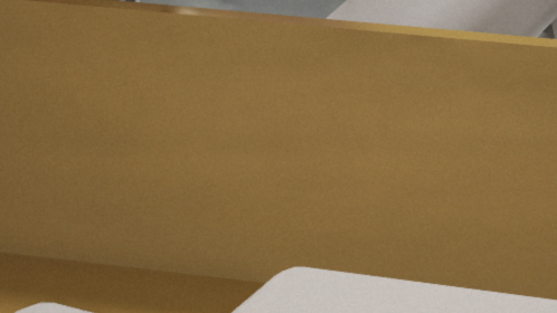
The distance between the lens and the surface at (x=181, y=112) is 15.8 inches.
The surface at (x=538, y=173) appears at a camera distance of 15.2 inches.
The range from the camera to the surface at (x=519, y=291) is 15.8 inches.
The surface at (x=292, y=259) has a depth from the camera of 16.2 inches.
